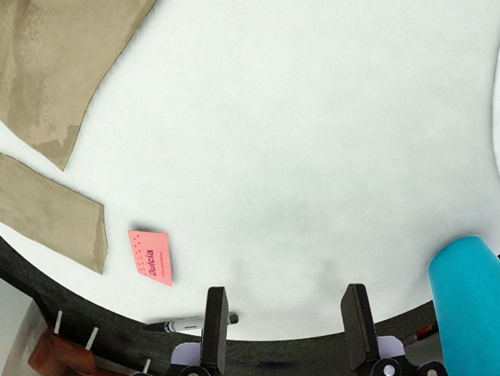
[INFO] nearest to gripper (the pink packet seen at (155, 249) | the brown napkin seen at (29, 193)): The pink packet.
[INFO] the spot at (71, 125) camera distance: 11.5 cm.
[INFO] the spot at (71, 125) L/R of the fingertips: Left.
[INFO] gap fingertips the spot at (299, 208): 5.1 cm.
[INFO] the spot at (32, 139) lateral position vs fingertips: Left by 16.0 cm.
